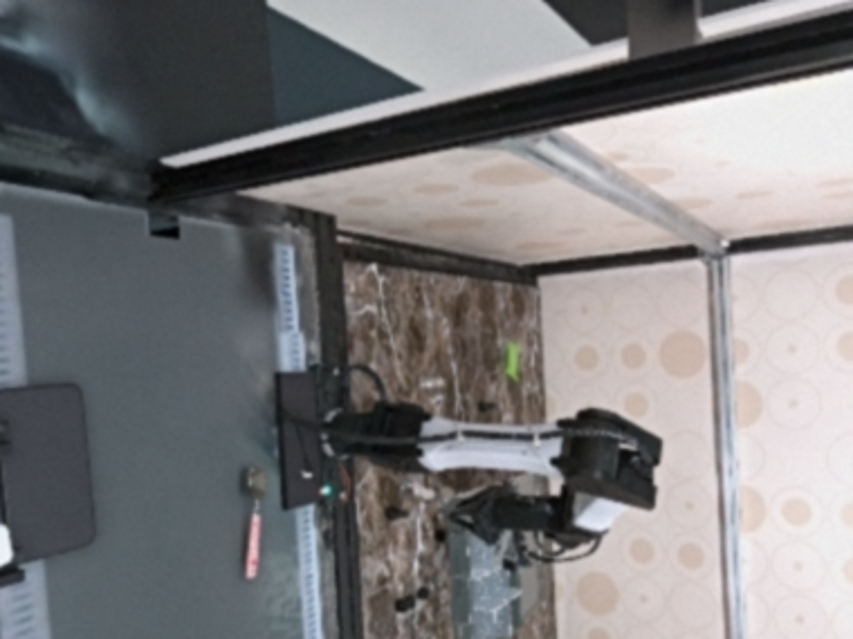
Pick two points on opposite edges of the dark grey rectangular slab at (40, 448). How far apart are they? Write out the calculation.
Real size: about 15.9 cm
Edge pixels: (34, 386), (51, 555)
Size in the image = sqrt((51 - 34)^2 + (555 - 386)^2) = 170 px
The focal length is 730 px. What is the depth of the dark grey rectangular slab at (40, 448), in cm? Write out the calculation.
Depth = focal length * real size / size in the image = 730 * 15.9 / 170 = 68.3 cm
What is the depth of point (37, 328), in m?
0.680
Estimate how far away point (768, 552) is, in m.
1.534
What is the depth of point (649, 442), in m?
0.916
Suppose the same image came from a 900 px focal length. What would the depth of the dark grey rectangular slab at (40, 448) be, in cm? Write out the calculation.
Depth = focal length * real size / size in the image = 900 * 15.9 / 170 = 84.2 cm
